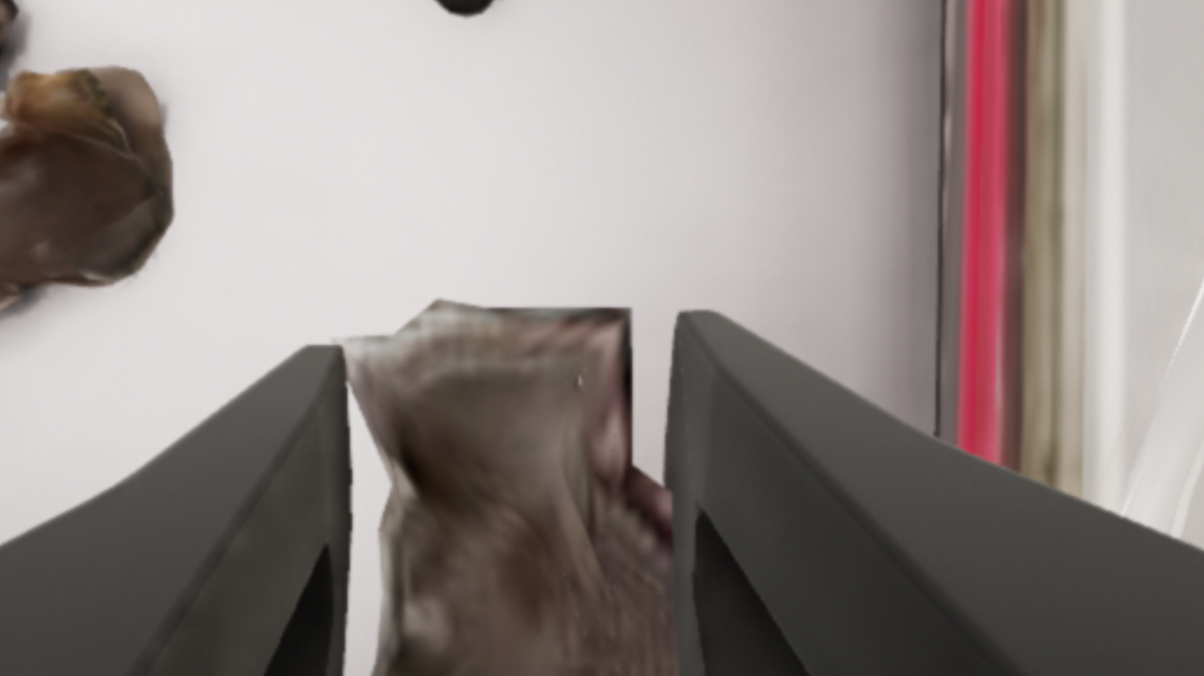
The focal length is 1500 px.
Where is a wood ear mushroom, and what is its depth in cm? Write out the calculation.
Position in the image: (554, 621)
Edge pixels: (380, 597), (673, 592)
Apparent span = sqrt((673 - 380)^2 + (597 - 592)^2) = 293 px
Physical span: about 2.1 cm
Distance = focal length * physical span / apparent span = 1500 * 2.1 / 293 = 10.8 cm
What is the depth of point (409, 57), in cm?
27.1
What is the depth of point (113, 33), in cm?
26.9
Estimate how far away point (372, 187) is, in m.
0.270
